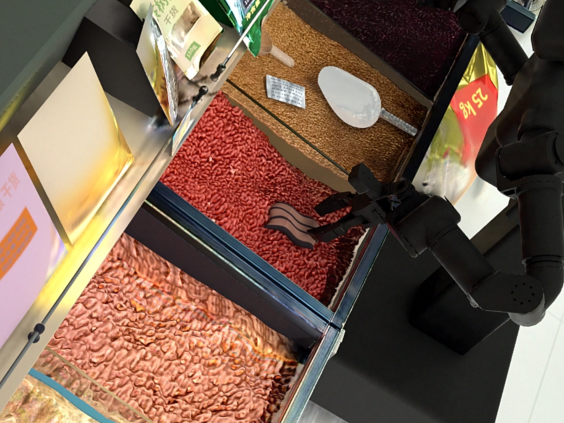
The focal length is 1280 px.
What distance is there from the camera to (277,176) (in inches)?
114.68

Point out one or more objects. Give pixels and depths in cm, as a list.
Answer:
- foil pack [159, 76]: 215.1 cm
- white printed packet [281, 94]: 297.8 cm
- white scoop [358, 112]: 304.9 cm
- wavy striped strip [285, 213]: 281.7 cm

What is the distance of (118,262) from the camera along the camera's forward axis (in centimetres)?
259.6

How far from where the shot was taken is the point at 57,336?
8.116ft

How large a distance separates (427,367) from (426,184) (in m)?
0.63

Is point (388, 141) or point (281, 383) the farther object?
point (388, 141)

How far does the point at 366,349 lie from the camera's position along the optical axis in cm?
325.6

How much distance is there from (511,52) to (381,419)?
998mm

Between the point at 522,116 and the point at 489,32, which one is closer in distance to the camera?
the point at 522,116

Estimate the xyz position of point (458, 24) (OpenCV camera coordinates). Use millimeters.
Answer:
(472, -501, 3435)

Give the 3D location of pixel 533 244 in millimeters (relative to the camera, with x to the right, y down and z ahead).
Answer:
(490, 64, 2495)

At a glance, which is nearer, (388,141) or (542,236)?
(542,236)

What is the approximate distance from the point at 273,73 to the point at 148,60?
0.94 metres

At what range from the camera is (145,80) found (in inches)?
85.09

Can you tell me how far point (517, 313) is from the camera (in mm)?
2431

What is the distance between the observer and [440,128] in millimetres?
3578

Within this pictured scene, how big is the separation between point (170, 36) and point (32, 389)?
720 mm

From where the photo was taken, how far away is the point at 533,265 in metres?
2.49
